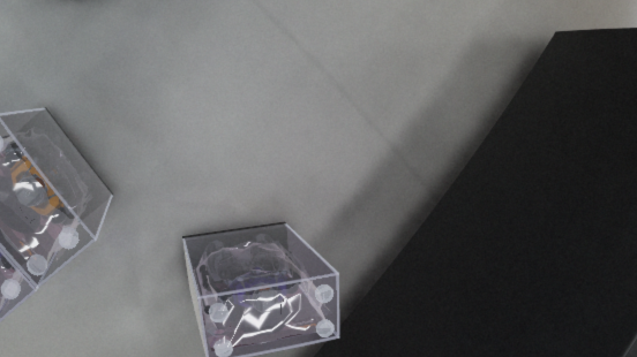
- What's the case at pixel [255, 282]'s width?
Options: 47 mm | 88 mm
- 88 mm
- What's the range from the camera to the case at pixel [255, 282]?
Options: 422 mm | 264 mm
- 264 mm
